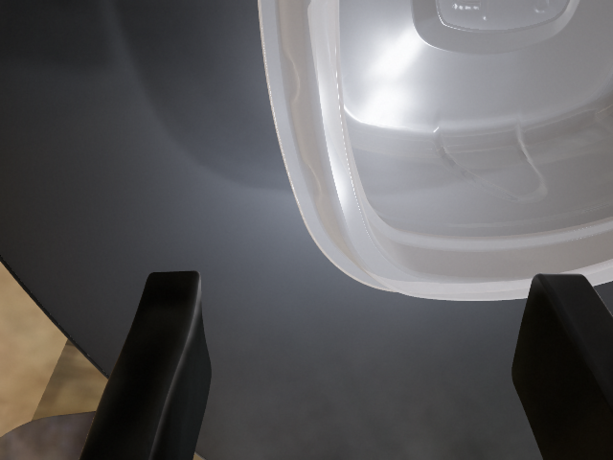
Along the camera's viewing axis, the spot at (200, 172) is 0.174 m out.
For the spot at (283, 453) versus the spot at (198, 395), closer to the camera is the spot at (198, 395).
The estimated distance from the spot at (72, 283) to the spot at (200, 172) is 0.051 m.
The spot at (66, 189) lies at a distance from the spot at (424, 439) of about 0.196 m.
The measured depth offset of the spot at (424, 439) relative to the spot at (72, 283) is 0.096 m.
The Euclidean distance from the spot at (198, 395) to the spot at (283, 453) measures 0.174 m.
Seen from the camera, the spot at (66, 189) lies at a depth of 0.163 m.
